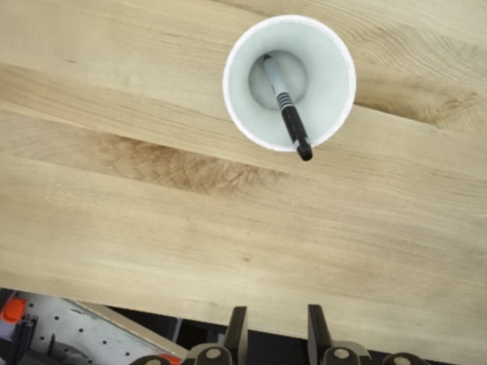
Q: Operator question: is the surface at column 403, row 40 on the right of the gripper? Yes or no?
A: yes
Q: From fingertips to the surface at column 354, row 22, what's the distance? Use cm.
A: 27.3
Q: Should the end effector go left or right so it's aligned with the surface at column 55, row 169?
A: left
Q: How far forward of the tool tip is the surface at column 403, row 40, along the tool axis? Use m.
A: 0.172
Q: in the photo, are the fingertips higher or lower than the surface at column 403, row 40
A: lower
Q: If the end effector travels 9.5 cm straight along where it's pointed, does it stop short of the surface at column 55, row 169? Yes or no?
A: yes
